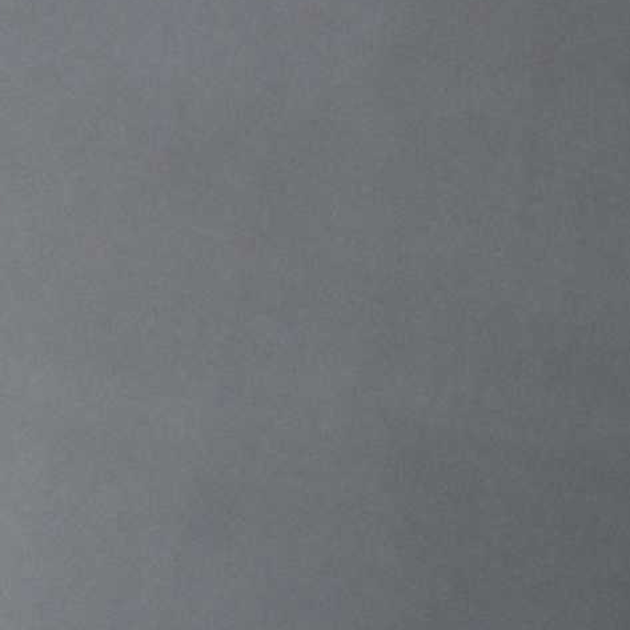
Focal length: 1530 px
What depth would a depth sensor at the camera report for the spot at pixel [147, 329]? -> 5.1 cm
How far away from the viewer does the spot at pixel [608, 188] sit? -> 5.4 cm
At what distance from the camera does the spot at pixel [229, 521] appear? -> 4.8 cm
